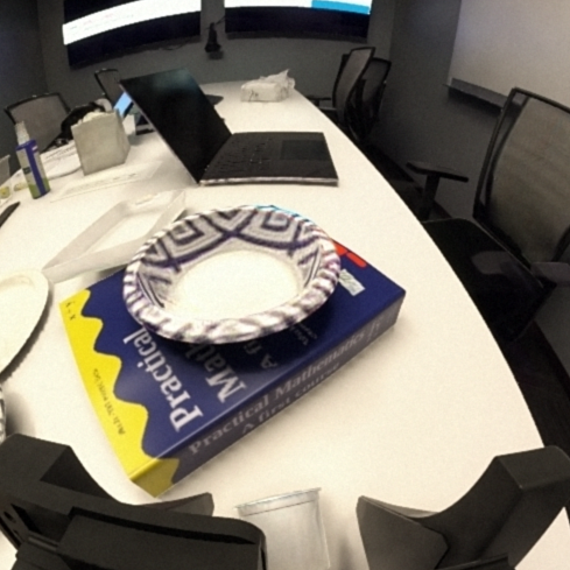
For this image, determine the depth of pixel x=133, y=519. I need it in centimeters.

~3.2 centimeters.

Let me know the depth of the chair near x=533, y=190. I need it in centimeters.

~84.3 centimeters.

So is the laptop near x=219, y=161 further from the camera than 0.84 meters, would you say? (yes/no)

No.

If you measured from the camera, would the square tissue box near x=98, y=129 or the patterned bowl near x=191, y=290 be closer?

The patterned bowl.

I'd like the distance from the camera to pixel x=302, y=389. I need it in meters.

~0.215 meters.

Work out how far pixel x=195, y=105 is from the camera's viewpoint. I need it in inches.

~24.6 inches.

